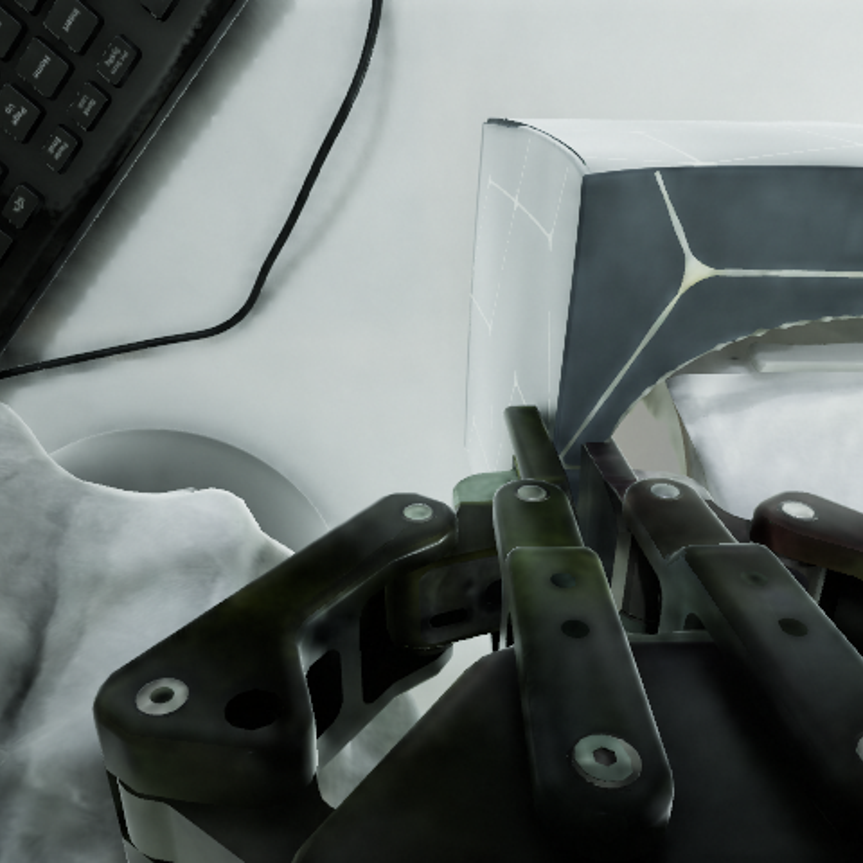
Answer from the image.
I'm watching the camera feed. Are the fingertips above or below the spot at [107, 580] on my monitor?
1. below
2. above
2
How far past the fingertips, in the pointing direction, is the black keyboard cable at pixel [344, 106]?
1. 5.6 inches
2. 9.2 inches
1
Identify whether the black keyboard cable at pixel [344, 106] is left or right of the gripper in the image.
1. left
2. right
1
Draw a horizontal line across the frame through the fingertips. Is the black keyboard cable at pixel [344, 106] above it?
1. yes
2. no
1
